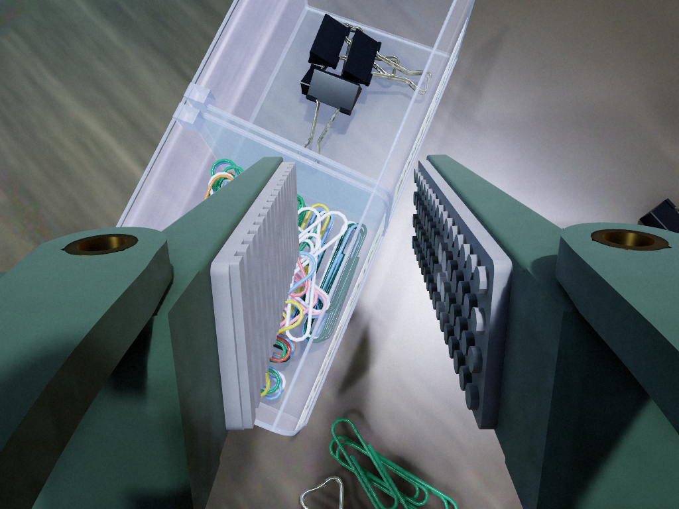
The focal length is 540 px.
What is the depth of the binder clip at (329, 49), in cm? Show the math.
True size ≈ 1.9 cm
Opposite edges: (323, 65), (340, 23)
Apparent size = √((340 − 323)² + (65 − 23)²) = 45 px
Distance = focal length × true size ÷ apparent size = 540 × 1.9 ÷ 45 = 22.8 cm
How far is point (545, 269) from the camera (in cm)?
5.3
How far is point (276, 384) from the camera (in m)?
0.189
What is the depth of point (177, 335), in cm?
4.7
